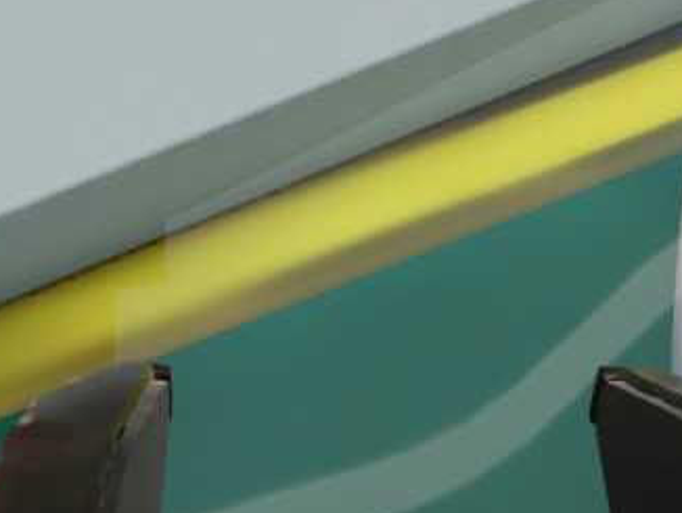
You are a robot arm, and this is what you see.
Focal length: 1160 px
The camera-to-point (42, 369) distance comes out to 0.177m.
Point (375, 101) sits 0.192m from the camera.
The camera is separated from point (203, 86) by 0.184m.
